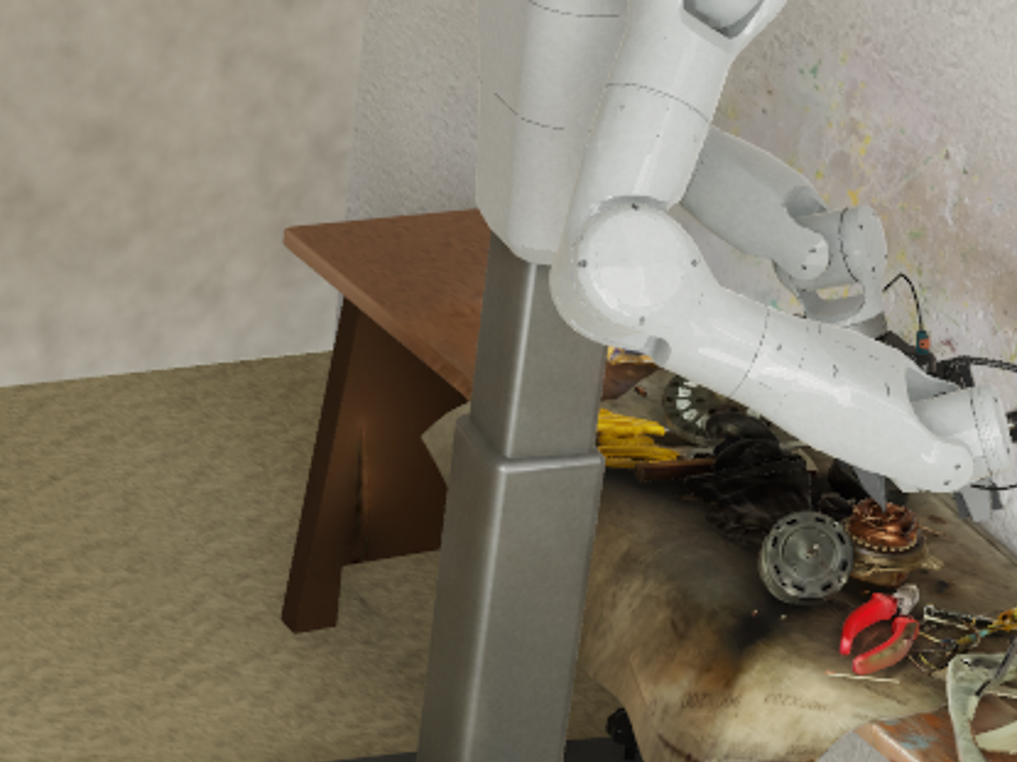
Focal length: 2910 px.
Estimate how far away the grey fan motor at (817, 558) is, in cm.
294.1
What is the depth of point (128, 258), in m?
4.200
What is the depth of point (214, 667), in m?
3.583
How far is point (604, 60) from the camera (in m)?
2.554
